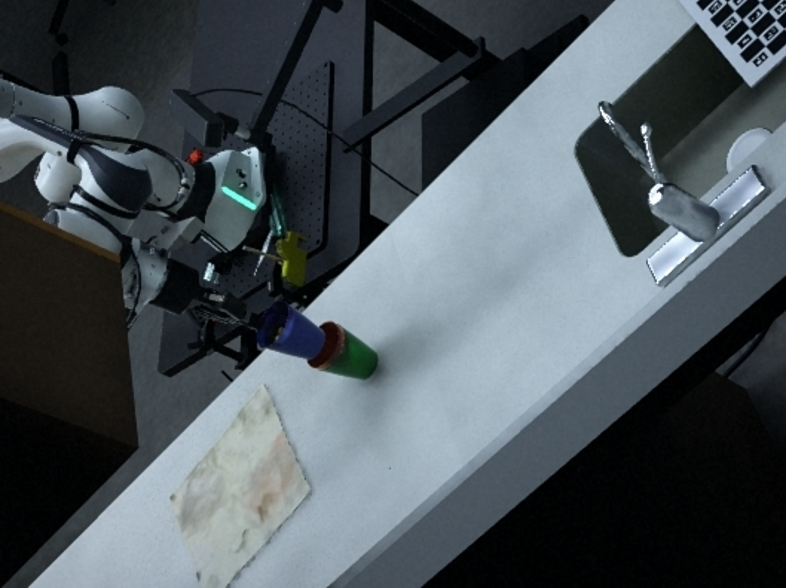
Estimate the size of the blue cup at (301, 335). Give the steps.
Physical size: about 9.7 cm
Opposite edges: (266, 321), (323, 344)
Apparent size = sqrt((323 - 266)^2 + (344 - 321)^2) = 61 px
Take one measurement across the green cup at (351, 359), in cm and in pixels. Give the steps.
Physical size: about 6.2 cm
Opposite edges: (345, 376), (359, 339)
Apparent size = sqrt((359 - 345)^2 + (376 - 339)^2) = 40 px
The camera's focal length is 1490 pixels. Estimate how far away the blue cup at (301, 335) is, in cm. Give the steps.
Depth = focal length * physical size / apparent size = 1490 * 9.7 / 61 = 236.9 cm
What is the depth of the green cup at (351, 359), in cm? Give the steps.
Depth = focal length * physical size / apparent size = 1490 * 6.2 / 40 = 230.9 cm
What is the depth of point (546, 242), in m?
2.187
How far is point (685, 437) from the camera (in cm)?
257.4
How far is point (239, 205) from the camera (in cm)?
284.6
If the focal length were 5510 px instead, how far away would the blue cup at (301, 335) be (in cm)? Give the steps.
Depth = focal length * physical size / apparent size = 5510 * 9.7 / 61 = 876.2 cm
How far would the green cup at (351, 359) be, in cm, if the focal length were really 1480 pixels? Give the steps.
Depth = focal length * physical size / apparent size = 1480 * 6.2 / 40 = 229.4 cm
